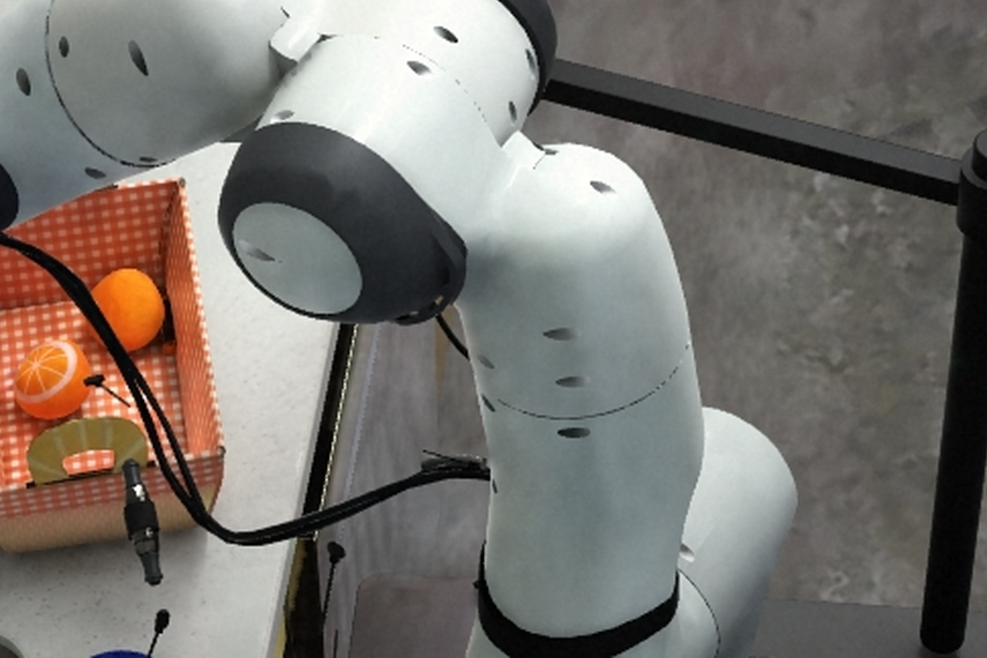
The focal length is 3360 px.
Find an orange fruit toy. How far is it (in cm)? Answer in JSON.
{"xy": [60, 377], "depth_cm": 230.1}
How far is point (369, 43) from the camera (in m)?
1.60
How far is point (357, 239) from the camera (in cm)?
155.1
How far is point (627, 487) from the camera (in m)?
1.68
